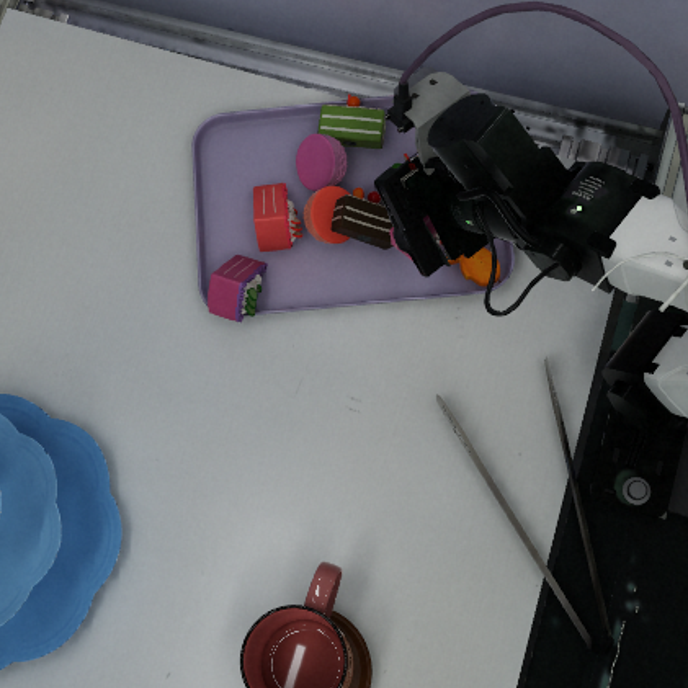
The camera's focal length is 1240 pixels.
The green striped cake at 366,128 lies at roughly 1.2 metres from the camera.
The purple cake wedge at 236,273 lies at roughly 1.2 metres from the camera.
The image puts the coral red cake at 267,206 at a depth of 1.2 metres.
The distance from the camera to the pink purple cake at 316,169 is 1.2 metres.
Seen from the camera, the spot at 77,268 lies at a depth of 1.2 metres.
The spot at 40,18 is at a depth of 1.3 metres.
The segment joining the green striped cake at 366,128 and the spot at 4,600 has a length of 0.6 metres.
